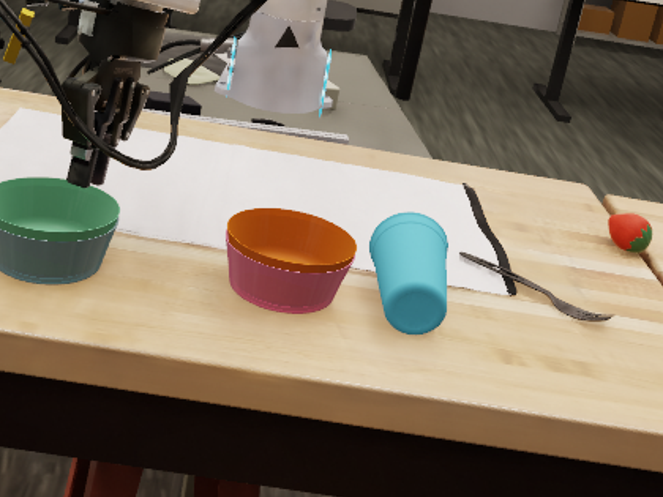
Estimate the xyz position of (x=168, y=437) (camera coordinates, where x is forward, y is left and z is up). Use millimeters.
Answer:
(879, 135, -156)

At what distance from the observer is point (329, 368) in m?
0.869

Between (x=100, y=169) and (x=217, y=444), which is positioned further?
(x=100, y=169)

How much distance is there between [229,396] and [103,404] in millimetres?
105

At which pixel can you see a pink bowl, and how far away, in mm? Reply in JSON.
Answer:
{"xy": [294, 286], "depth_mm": 916}

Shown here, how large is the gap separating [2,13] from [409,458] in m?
0.492

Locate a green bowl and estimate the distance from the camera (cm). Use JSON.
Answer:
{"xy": [43, 199], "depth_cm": 96.8}

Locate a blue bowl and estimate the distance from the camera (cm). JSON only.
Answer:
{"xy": [82, 256], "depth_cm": 89.4}

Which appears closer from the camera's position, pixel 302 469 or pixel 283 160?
pixel 302 469

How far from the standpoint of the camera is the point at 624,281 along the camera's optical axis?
1155 millimetres

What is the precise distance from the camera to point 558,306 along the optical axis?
1056 mm

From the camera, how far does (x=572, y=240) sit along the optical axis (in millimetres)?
1237

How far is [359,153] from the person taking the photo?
1.375 metres

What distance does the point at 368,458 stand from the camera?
35.21 inches

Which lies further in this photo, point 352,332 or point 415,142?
point 415,142

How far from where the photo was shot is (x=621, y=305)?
3.599ft

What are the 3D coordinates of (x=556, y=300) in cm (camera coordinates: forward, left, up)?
(106.4, -22.2, -5.1)

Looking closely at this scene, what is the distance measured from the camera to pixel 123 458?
0.886 m

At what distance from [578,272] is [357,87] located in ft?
3.957

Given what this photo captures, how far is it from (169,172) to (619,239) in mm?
518
